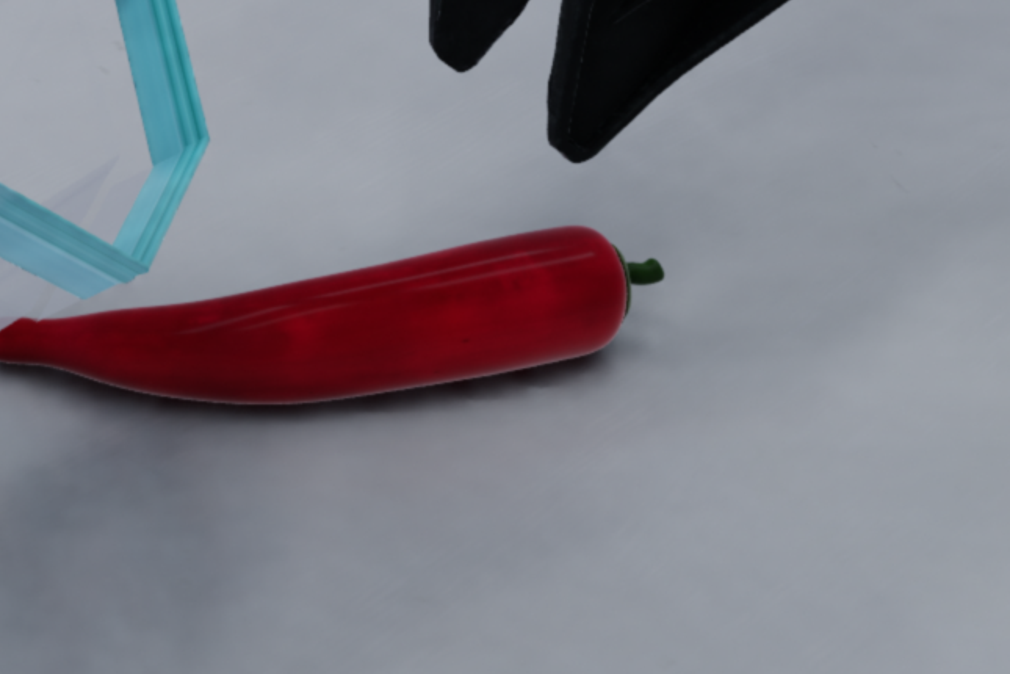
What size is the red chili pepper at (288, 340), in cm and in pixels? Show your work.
Actual span ≈ 15.6 cm
Edges: (79, 376), (663, 277)
Span in the image = √((663 − 79)² + (376 − 277)²) = 592 px
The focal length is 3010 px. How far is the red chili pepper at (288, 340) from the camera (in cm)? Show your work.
Depth = focal length × actual span / span in the image = 3010 × 15.6 / 592 = 79.3 cm
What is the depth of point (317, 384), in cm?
73.3
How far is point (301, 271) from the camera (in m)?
0.805
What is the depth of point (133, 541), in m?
0.683
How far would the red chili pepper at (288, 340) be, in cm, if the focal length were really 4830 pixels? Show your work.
Depth = focal length × actual span / span in the image = 4830 × 15.6 / 592 = 127.3 cm
